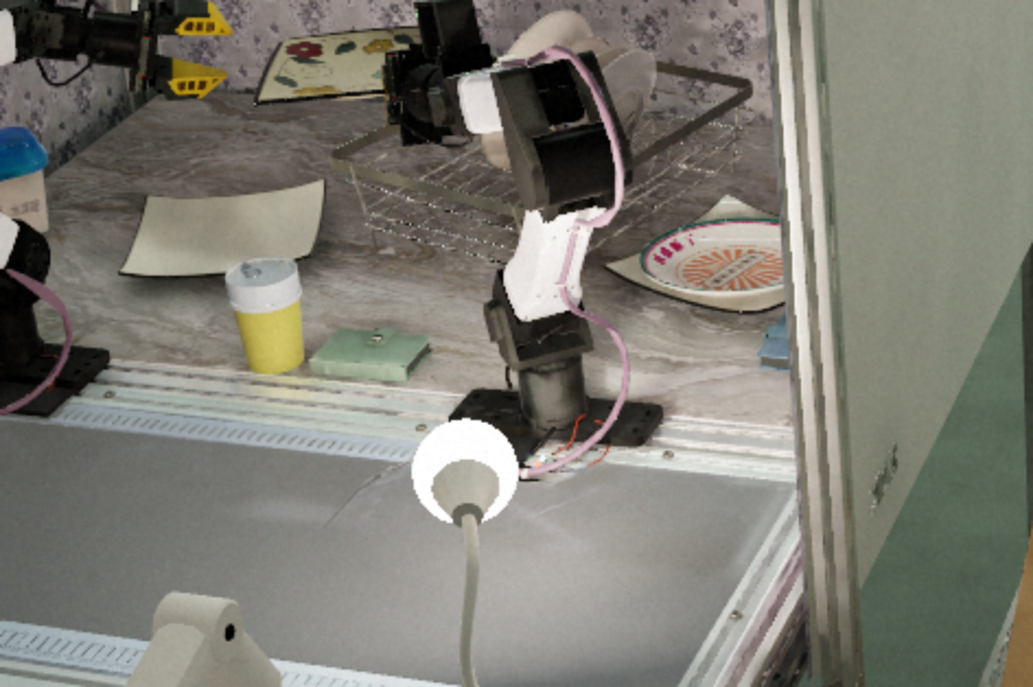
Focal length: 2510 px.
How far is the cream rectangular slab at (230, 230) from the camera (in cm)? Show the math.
Physical span ≈ 21.3 cm
Opposite edges: (133, 240), (321, 222)
Span in the image = √((321 - 133)² + (240 - 222)²) = 189 px
Distance = focal length · physical span / span in the image = 2510 · 21.3 / 189 = 282.9 cm
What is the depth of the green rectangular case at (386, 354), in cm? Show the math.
Physical span ≈ 11.2 cm
Opposite edges: (319, 348), (428, 358)
Span in the image = √((428 - 319)² + (358 - 348)²) = 109 px
Distance = focal length · physical span / span in the image = 2510 · 11.2 / 109 = 257.9 cm
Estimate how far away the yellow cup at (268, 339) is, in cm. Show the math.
Physical span ≈ 5.9 cm
Opposite edges: (243, 343), (301, 335)
Span in the image = √((301 - 243)² + (343 - 335)²) = 59 px
Distance = focal length · physical span / span in the image = 2510 · 5.9 / 59 = 251.0 cm
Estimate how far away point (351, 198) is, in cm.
295.8
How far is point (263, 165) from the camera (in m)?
3.069
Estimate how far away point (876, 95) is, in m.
2.187
